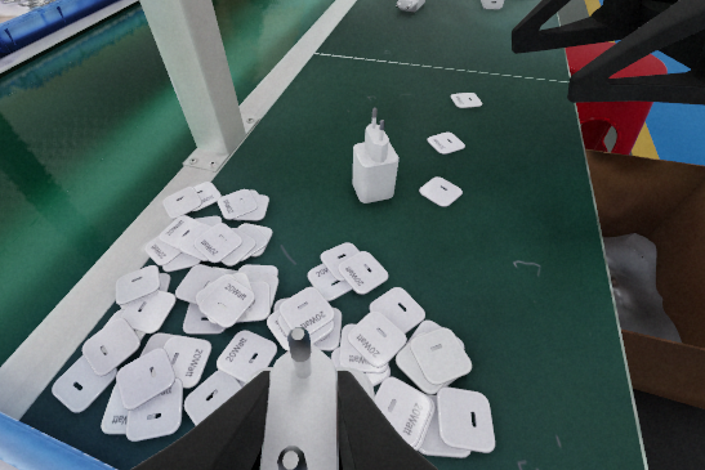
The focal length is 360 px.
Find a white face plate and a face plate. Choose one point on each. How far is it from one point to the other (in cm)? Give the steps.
White face plate: pixel (401, 296), depth ≈ 26.3 cm
Face plate: pixel (206, 241), depth ≈ 29.4 cm
Offset in the image plane ≈ 15.7 cm
Depth offset = 29.4 - 26.3 = 3.1 cm
Straight-line distance = √(offset in the image plane² + depth offset²) = √(15.7² + 3.1²) = 16.0 cm
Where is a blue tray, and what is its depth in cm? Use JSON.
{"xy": [48, 452], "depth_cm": 18.1}
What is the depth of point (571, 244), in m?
0.293
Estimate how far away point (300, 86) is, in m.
0.476
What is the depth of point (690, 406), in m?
0.660
